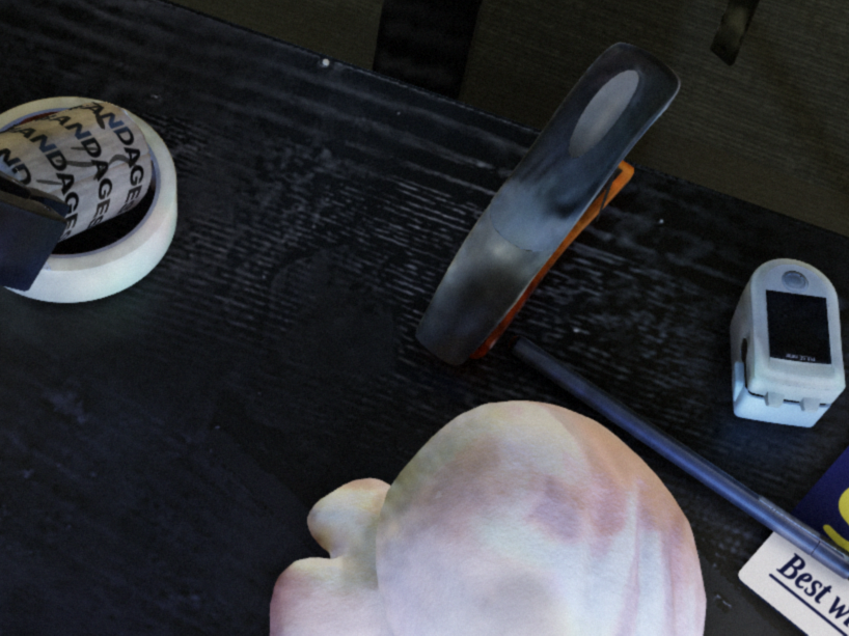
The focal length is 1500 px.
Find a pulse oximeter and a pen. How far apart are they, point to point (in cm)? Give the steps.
Pulse oximeter: at (778, 365), depth ~ 58.2 cm
Pen: at (604, 403), depth ~ 59.8 cm
Offset across the image ~ 6.6 cm
Depth offset = 59.8 - 58.2 = 1.6 cm
Distance = sqrt(offset across the image**2 + depth offset**2) = sqrt(6.6**2 + 1.6**2) = 6.8 cm
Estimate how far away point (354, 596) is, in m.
0.490
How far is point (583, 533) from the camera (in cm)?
43.0
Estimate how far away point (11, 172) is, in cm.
57.1
